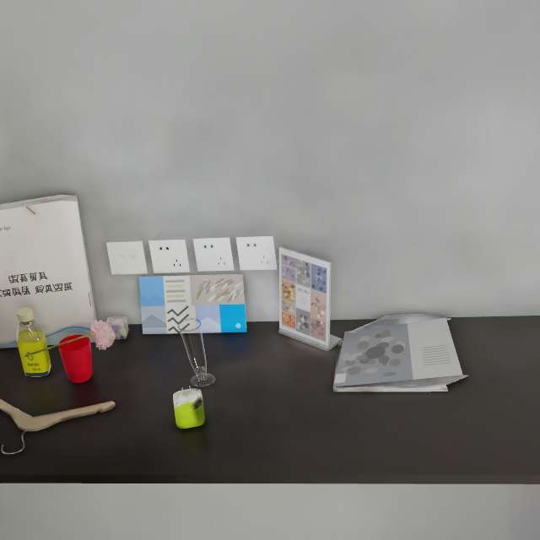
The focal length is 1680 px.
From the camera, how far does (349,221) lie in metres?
3.786

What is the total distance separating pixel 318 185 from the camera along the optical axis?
375.1 centimetres

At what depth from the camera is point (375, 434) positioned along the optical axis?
11.473ft

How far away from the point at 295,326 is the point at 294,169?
1.220 feet

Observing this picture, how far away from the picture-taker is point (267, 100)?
3.667 m

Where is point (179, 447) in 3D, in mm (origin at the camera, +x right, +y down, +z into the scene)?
(-190, 373, 3531)

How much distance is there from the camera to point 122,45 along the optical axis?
364.9 cm

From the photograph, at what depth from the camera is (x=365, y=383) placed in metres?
3.637

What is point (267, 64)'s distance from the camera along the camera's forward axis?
11.890 feet

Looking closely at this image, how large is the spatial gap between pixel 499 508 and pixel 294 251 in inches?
34.37

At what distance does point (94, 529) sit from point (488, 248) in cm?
130.9

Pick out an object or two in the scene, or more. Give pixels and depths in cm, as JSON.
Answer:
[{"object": "beige wooden hanger", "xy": [42, 421], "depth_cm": 366.0}, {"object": "grey magazine", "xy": [428, 358], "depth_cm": 368.9}, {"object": "menu stand", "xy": [308, 274], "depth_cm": 377.2}, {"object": "blue patterned panel", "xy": [159, 301], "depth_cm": 393.1}, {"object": "pink flower", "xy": [104, 342], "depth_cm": 378.2}, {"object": "red cup", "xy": [73, 360], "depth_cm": 375.5}]

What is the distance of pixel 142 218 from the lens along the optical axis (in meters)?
3.856

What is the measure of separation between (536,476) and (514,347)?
1.571ft

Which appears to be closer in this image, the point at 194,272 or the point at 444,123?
the point at 444,123

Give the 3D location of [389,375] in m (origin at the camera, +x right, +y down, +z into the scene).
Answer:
(0.259, 0.230, 3.649)

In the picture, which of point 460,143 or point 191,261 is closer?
point 460,143
